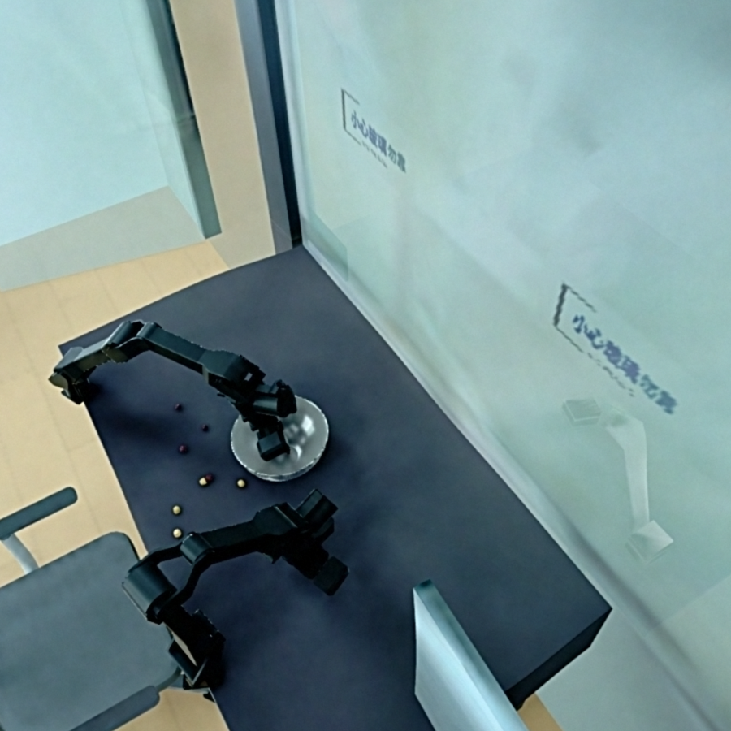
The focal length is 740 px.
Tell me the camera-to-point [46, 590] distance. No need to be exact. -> 187 cm
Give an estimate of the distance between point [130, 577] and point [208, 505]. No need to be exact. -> 52 cm
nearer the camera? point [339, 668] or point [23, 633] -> point [339, 668]
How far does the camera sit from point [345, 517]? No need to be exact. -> 156 cm
